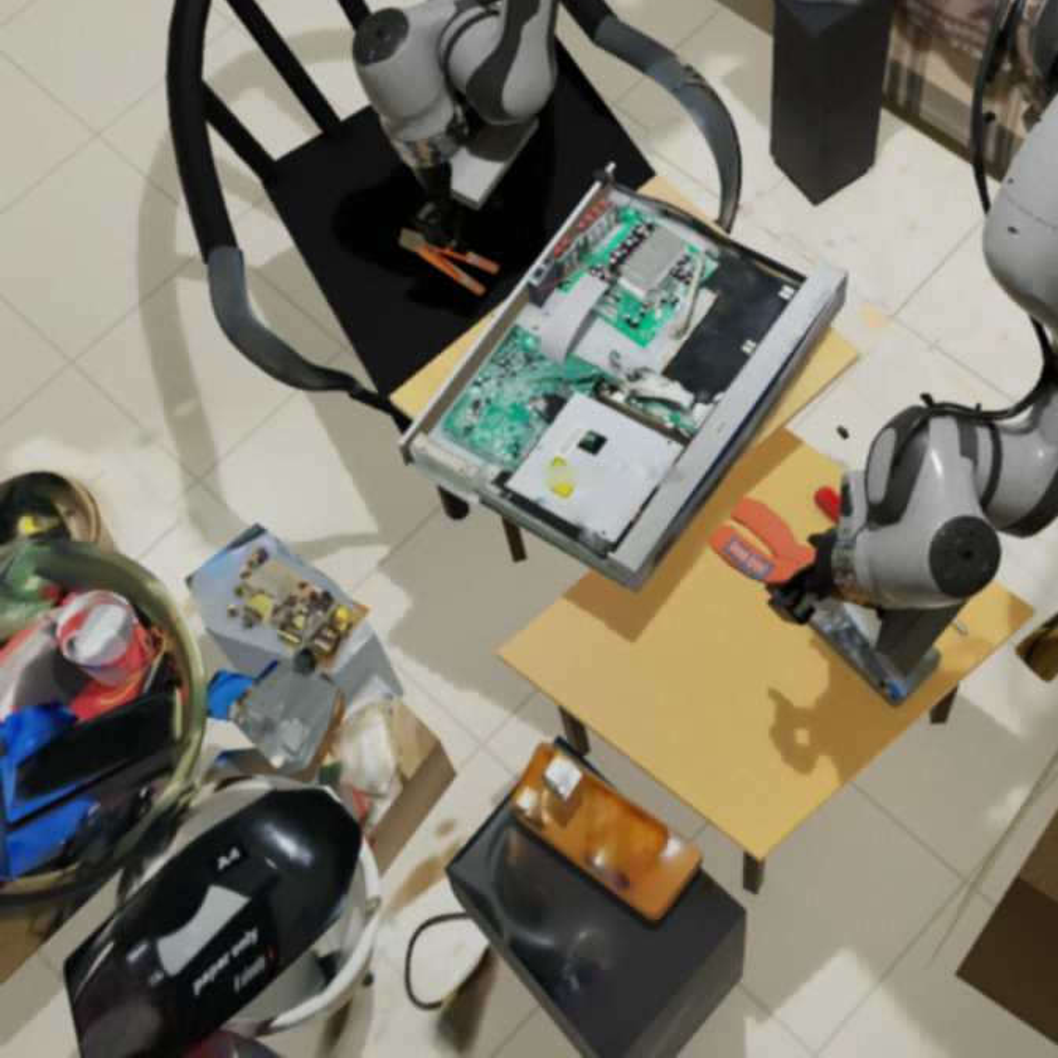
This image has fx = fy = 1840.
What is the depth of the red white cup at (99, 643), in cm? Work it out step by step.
Physical span ≈ 9.8 cm
Edge pixels: (78, 665), (133, 611)
Span in the image = √((133 - 78)² + (665 - 611)²) = 77 px
Depth = focal length · physical span / span in the image = 1840 · 9.8 / 77 = 234.2 cm
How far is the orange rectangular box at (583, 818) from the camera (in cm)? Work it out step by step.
Physical span ≈ 21.2 cm
Edge pixels: (521, 776), (683, 888)
Span in the image = √((683 - 521)² + (888 - 776)²) = 197 px
Depth = focal length · physical span / span in the image = 1840 · 21.2 / 197 = 198.0 cm
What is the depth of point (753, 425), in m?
2.070
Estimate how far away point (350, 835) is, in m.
2.131
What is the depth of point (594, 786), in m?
1.996
